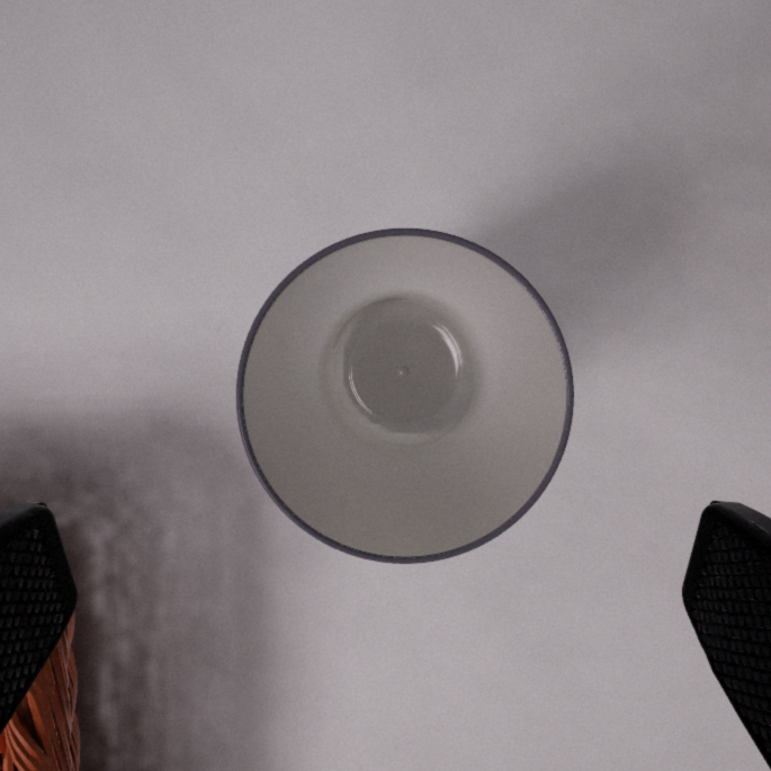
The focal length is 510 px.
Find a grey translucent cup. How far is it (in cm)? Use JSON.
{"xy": [395, 343], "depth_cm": 19.7}
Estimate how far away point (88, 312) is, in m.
0.199
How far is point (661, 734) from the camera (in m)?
0.217
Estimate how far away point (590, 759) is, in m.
0.218
